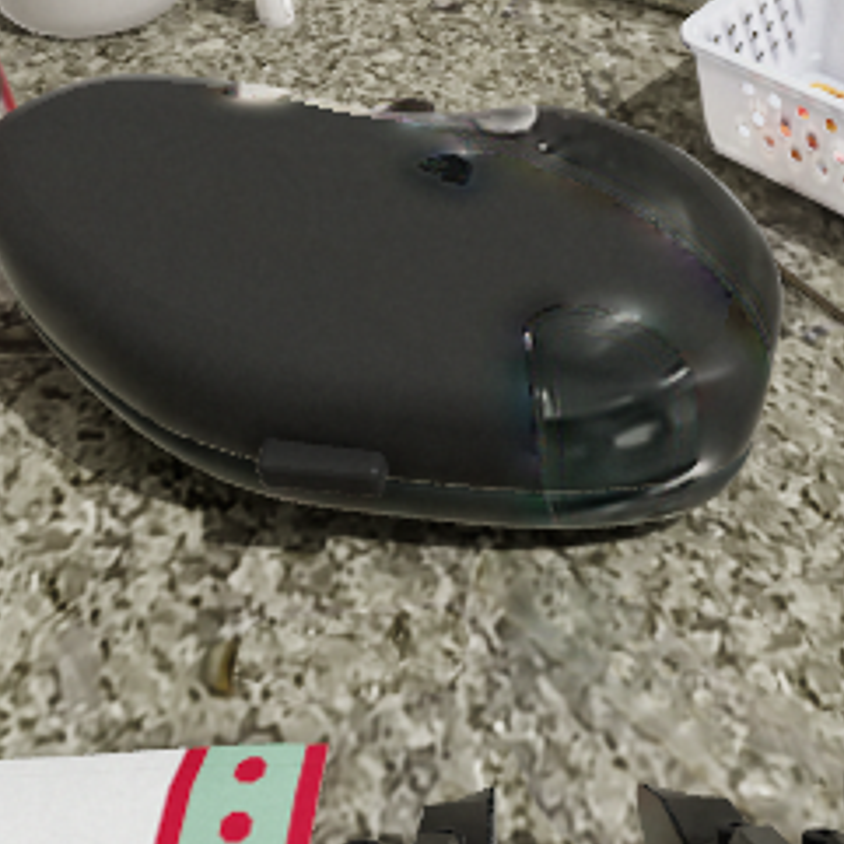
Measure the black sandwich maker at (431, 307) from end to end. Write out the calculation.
Physical size ≈ 22.6 cm
Edge pixels: (4, 273), (777, 336)
Apparent size = √((777 − 4)² + (336 − 273)²) = 776 px
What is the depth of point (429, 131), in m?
0.333
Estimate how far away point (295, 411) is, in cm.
27.1
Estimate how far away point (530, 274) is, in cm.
28.9
